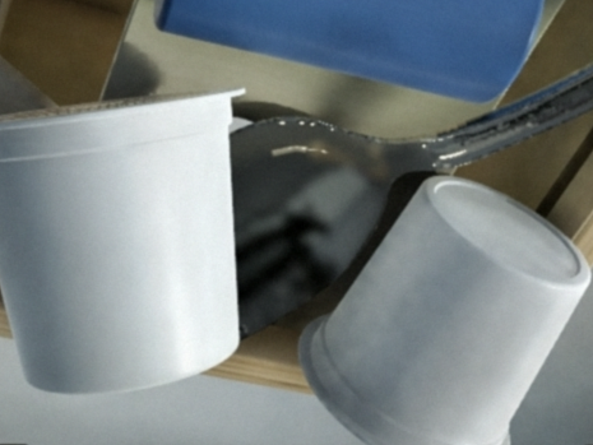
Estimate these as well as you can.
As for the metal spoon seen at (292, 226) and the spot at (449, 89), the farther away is the metal spoon seen at (292, 226).
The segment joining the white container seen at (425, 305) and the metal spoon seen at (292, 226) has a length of 40 mm.
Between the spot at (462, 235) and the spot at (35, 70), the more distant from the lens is the spot at (35, 70).
